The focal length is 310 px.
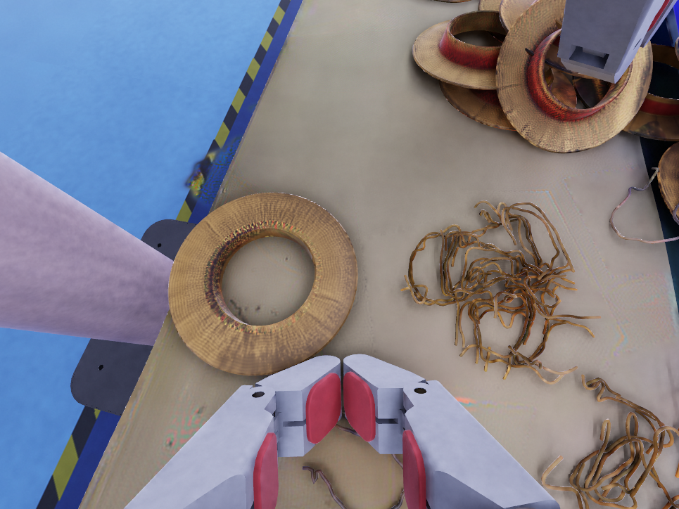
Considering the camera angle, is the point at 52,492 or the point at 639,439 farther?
the point at 52,492

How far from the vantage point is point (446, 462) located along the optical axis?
0.101 meters

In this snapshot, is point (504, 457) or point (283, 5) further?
point (283, 5)

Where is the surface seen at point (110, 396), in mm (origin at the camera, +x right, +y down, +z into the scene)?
(-523, 325, 722)

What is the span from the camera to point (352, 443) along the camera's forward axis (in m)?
0.195

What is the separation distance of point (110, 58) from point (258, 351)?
1920 mm

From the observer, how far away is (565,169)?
0.265m

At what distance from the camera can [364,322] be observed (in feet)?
0.732

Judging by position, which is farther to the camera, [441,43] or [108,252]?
[108,252]

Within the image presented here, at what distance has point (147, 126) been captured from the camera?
1.316 m

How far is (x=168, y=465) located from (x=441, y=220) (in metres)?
0.226

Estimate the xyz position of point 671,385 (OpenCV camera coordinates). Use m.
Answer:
(0.225, 0.088, 0.204)

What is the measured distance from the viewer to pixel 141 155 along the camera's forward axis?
1.263 metres

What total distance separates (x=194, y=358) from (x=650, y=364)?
0.316 metres

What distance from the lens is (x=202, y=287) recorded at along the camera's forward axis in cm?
21.8

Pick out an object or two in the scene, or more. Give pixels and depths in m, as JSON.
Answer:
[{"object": "ribbed brown ring", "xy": [266, 215], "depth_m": 0.236}]

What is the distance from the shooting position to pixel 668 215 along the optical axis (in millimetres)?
249

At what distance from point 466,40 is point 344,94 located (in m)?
0.154
